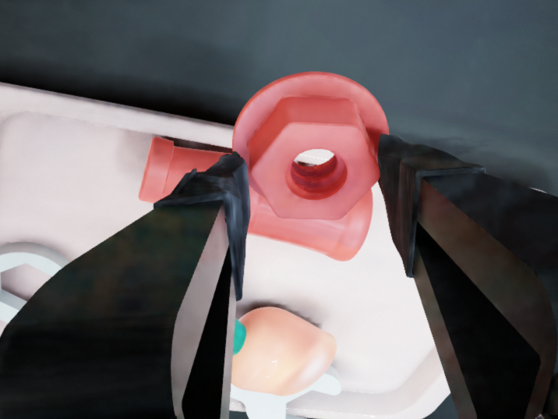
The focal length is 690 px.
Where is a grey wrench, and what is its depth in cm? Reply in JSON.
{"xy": [34, 252], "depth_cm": 25.1}
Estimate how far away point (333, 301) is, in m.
0.290
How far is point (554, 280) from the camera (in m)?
0.078
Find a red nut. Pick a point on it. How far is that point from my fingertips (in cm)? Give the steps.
Where the fingertips would meet: pixel (308, 154), depth ≈ 14.8 cm
Red nut: pixel (326, 123), depth ≈ 13.6 cm
Ahead = object depth - fingertip depth = 13.6 - 14.8 = -1.2 cm
Right of the fingertips ≈ 0.4 cm
Down from the fingertips ≈ -0.4 cm
Straight-line distance = sqrt(ahead^2 + right^2 + down^2) = sqrt((-1.2)^2 + 0.4^2 + (-0.4)^2) = 1.3 cm
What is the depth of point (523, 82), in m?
0.228
